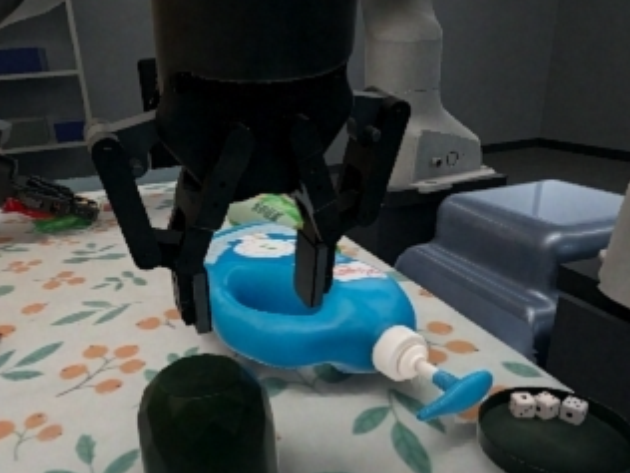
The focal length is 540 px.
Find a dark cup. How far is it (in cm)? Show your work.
Position in the image: (228, 470)
Edges: (139, 448), (274, 431)
Span in the image = sqrt((274 - 139)^2 + (448 - 431)^2) = 136 px
Physical span: about 7.1 cm
Distance from the camera = focal length * physical span / span in the image = 540 * 7.1 / 136 = 28.2 cm
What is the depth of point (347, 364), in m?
0.377
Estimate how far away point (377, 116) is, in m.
0.237
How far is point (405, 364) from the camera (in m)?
0.352
